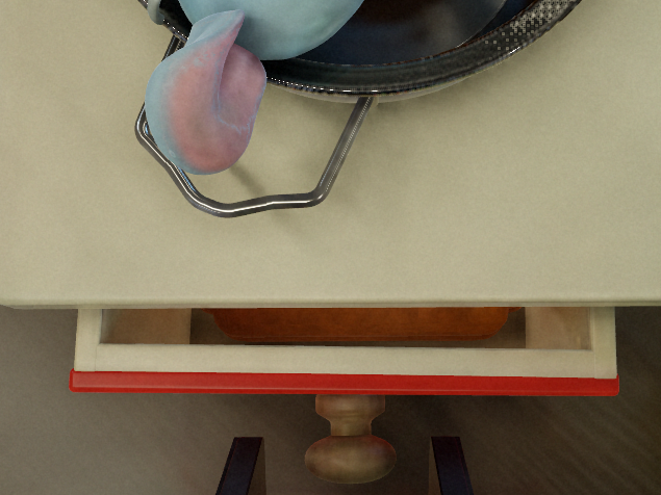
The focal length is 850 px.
Where along the depth axis is pixel (x=36, y=150), counting from the camera? I need it in m.
=> 0.174 metres
How far is pixel (x=178, y=472) from where the picture was taken? I need it in m.
=> 0.270 metres
I'd like to know the distance between pixel (x=36, y=150) and pixel (x=323, y=383). I need it in m.
=> 0.075 metres
Is it pixel (x=323, y=383) or pixel (x=203, y=6) that's closer to the camera?
=> pixel (x=203, y=6)
What is the depth value of pixel (x=307, y=164)? I need it in m.
=> 0.170 metres
quick q: pixel (x=126, y=165) under 0.1 metres from the cam? Answer yes or no.
=> no
